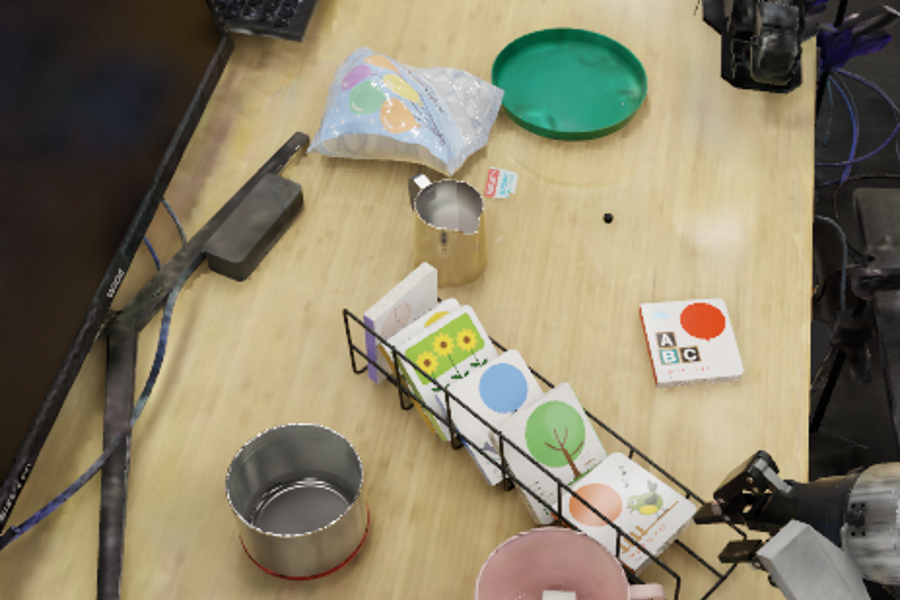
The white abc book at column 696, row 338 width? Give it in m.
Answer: Around 0.09 metres.
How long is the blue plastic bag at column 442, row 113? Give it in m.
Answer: Around 0.18 metres.
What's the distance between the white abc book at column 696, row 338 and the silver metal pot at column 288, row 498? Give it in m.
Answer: Around 0.43 metres.
